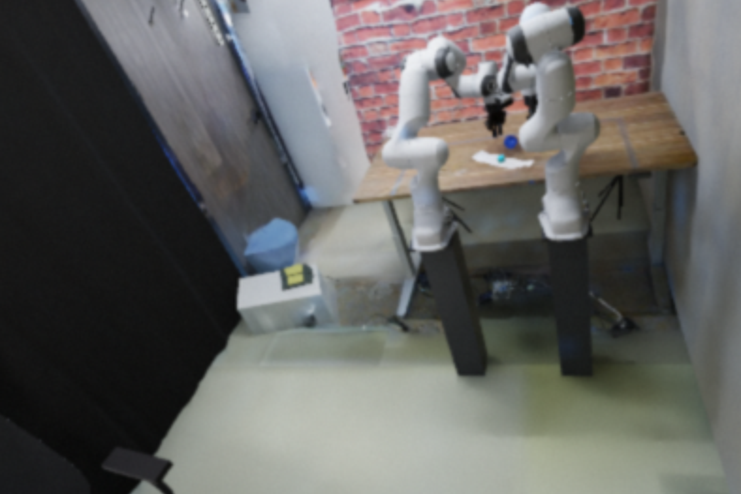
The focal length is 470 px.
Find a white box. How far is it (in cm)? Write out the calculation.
Pixel: (279, 290)
Endpoints: (237, 307), (328, 291)
Apparent size = √((328 − 237)² + (307 − 291)²) = 92 px
True size ≈ 56.1 cm
Depth = focal length × true size ÷ apparent size = 470 × 56.1 ÷ 92 = 286.6 cm
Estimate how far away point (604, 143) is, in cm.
209.9
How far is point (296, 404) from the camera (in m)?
2.493
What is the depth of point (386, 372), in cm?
251.1
